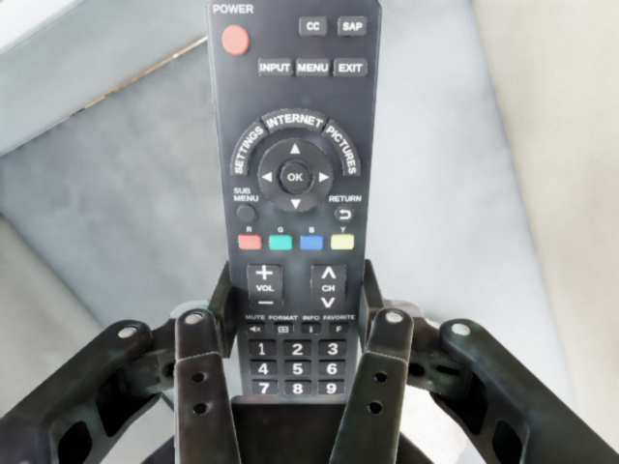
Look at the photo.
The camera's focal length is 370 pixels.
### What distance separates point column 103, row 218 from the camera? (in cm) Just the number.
34

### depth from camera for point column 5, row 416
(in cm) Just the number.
8

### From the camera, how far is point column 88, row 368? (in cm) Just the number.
10

